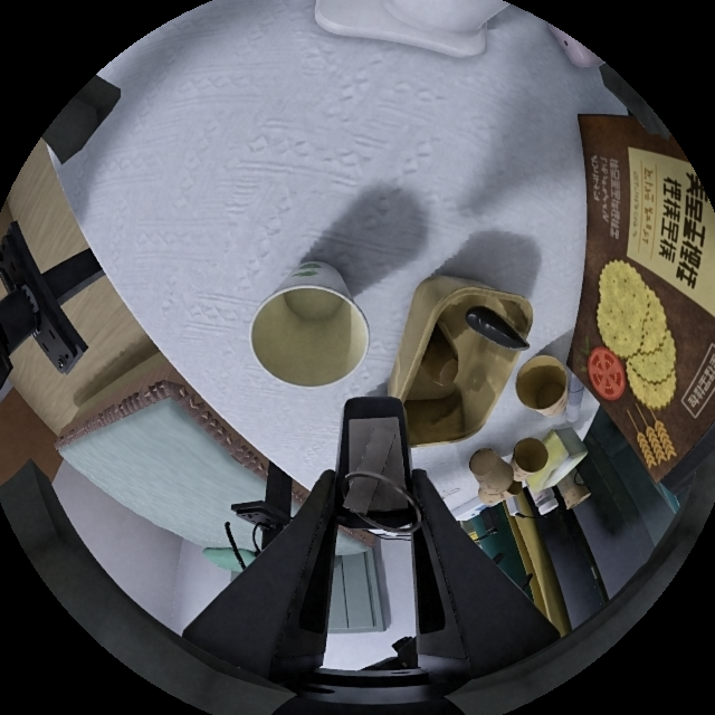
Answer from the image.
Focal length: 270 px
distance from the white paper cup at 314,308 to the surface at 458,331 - 140 mm
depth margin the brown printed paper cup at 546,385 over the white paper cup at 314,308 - 101 mm
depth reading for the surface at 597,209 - 163 mm
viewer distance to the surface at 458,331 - 250 mm
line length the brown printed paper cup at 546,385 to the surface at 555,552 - 1366 mm
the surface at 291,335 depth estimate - 200 mm
